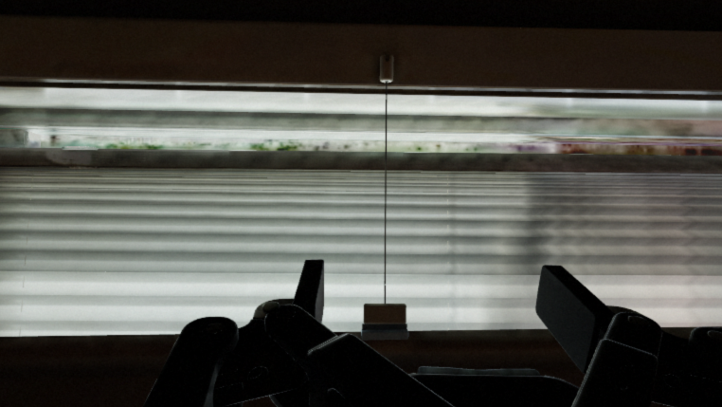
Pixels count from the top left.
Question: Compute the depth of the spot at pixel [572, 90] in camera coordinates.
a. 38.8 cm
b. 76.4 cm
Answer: a.

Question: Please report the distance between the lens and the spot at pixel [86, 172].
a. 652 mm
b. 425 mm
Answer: b.

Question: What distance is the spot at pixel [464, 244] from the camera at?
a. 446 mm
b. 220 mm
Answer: a.

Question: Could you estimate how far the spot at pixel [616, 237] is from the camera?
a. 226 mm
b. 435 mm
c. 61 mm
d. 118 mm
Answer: b.

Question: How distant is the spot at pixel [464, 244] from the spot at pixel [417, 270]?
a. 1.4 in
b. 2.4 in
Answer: b.

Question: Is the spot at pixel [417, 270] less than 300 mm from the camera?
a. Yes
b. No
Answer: b.

